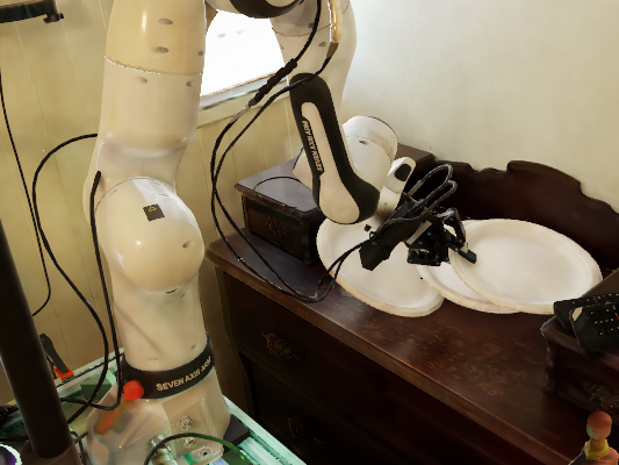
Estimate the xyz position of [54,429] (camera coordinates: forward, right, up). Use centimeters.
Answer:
(59.0, -19.9, -15.3)

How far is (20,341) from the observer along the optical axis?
21.52 inches

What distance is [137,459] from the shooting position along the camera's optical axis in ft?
3.237

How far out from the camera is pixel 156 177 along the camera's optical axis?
92.9 cm

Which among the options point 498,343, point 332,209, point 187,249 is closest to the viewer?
point 187,249

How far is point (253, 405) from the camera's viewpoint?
177.4 centimetres

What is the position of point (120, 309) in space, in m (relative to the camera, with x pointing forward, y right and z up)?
(0.937, -0.235, -0.096)

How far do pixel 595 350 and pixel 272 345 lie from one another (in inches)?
26.44

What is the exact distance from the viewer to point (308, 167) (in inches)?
47.12

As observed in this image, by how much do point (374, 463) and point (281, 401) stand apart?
0.966ft

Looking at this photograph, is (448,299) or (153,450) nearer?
(153,450)

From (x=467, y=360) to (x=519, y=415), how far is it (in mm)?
140

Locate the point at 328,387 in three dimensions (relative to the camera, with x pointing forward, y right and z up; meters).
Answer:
(1.414, 0.035, -0.292)

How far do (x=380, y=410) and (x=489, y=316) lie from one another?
24.9 centimetres

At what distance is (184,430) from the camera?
1.004 meters

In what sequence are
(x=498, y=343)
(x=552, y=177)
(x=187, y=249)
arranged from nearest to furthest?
(x=187, y=249) → (x=498, y=343) → (x=552, y=177)

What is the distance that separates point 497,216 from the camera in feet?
5.059

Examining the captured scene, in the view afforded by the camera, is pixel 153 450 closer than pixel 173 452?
Yes

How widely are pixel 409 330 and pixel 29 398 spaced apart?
798 millimetres

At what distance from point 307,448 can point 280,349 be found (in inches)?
12.16

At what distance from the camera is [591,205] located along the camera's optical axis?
53.51 inches

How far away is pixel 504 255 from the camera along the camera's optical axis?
1318mm

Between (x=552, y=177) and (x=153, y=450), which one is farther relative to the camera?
(x=552, y=177)
